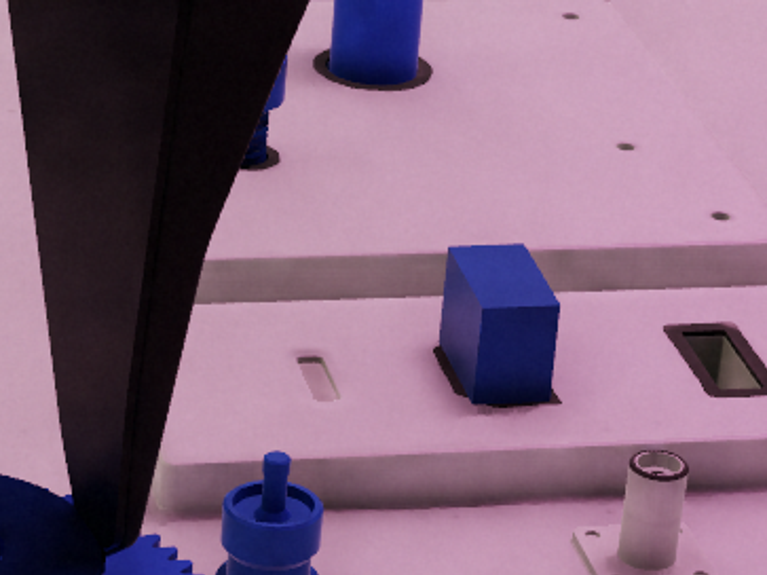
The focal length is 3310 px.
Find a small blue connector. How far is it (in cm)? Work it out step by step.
Position in the image: (275, 516)
Edges: (219, 535), (320, 538)
Apparent size = sqrt((320 - 219)^2 + (538 - 535)^2) = 101 px
True size: about 1.4 cm
Distance from the camera = focal length * true size / apparent size = 3310 * 1.4 / 101 = 45.9 cm
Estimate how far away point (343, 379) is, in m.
0.495
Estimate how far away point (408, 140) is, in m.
0.575
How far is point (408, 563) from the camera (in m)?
0.466
